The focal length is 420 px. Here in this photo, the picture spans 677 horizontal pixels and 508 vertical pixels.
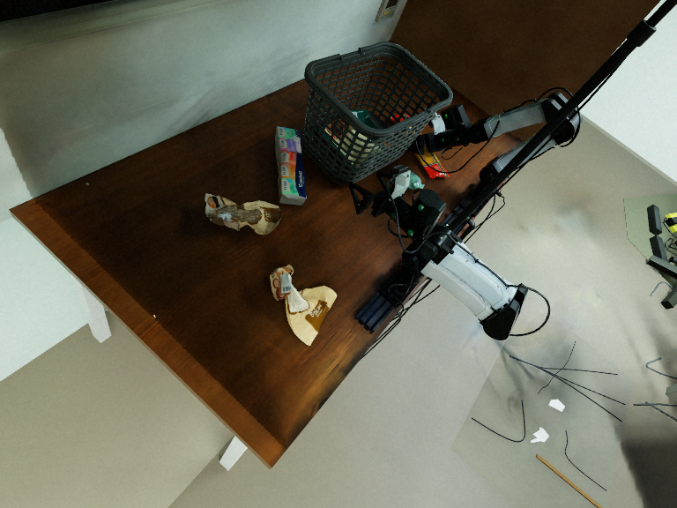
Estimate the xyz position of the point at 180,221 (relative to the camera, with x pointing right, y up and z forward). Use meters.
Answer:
(-0.404, 0.082, 1.079)

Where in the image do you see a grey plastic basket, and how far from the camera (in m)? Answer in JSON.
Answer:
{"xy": [420, 71], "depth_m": 1.346}

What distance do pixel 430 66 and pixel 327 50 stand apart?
0.572 metres

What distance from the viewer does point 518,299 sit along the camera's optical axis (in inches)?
40.85

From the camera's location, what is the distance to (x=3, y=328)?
122.4cm

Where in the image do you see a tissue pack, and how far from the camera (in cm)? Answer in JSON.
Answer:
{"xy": [286, 168], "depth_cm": 121.6}

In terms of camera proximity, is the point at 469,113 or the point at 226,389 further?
the point at 469,113

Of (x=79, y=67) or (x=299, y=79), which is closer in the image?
(x=79, y=67)

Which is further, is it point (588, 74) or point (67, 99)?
point (588, 74)

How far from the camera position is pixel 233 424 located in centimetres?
86.1

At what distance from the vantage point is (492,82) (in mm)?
1783

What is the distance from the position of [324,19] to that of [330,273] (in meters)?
0.887

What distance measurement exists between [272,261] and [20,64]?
25.10 inches

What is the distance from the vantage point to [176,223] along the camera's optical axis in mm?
1073

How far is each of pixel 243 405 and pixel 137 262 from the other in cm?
41.3

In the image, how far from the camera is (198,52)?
3.540 ft

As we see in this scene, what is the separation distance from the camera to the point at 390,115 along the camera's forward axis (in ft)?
4.857

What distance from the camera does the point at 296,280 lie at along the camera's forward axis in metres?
1.093

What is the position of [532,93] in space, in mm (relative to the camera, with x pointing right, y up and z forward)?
(787, 648, 1712)
